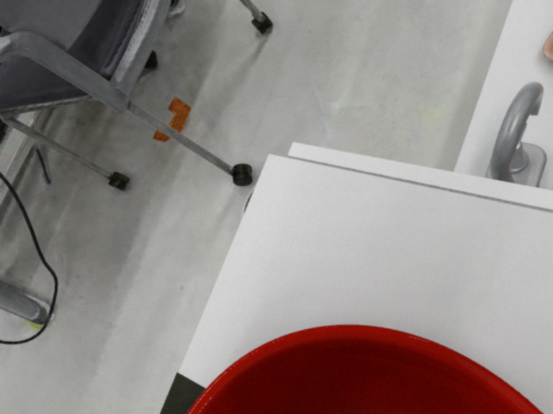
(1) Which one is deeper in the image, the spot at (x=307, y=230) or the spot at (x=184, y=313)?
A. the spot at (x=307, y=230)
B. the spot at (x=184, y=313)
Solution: B. the spot at (x=184, y=313)
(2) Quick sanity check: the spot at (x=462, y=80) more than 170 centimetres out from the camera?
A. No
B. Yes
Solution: A. No
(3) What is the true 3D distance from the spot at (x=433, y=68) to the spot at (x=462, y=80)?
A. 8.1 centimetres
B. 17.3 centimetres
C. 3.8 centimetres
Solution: A. 8.1 centimetres
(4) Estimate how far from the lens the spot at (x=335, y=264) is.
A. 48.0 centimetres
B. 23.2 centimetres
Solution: B. 23.2 centimetres
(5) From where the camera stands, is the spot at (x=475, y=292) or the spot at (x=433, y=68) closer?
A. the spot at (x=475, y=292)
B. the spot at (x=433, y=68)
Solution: A. the spot at (x=475, y=292)
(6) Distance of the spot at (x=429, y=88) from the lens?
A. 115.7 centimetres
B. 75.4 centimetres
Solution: A. 115.7 centimetres
